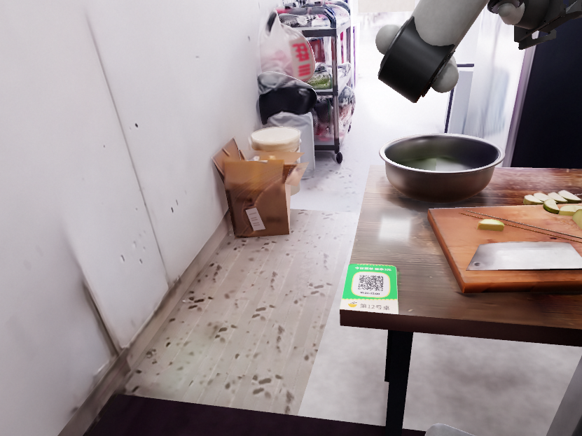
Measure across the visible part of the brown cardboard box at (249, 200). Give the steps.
Real size ~ 50.3 cm
Edge pixels: (241, 237), (262, 150)
Apparent size = sqrt((262 - 241)**2 + (237 - 150)**2) = 89 px
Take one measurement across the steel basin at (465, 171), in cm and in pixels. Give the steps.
Real size ~ 22.5 cm
Edge pixels: (385, 167), (494, 167)
Apparent size = 494 - 385 = 109 px
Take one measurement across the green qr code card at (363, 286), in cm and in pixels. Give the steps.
Real size ~ 8.3 cm
Edge pixels: (344, 285), (397, 290)
Apparent size = sqrt((397 - 344)**2 + (290 - 285)**2) = 53 px
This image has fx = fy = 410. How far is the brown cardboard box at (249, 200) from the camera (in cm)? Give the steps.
Depth = focal length * real size / apparent size = 410 * 50.3 / 89 = 231.7 cm
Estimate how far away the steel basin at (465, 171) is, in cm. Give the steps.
Depth = focal length * real size / apparent size = 410 * 22.5 / 109 = 84.6 cm
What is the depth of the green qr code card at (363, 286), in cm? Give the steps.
Depth = focal length * real size / apparent size = 410 * 8.3 / 53 = 64.2 cm
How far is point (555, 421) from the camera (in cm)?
52.2
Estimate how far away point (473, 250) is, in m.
0.69
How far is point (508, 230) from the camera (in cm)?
74.1
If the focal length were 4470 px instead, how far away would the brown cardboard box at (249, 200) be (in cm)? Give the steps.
Depth = focal length * real size / apparent size = 4470 * 50.3 / 89 = 2526.3 cm
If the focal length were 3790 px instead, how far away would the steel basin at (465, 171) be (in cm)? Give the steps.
Depth = focal length * real size / apparent size = 3790 * 22.5 / 109 = 782.3 cm
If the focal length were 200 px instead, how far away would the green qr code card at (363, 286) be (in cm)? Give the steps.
Depth = focal length * real size / apparent size = 200 * 8.3 / 53 = 31.3 cm
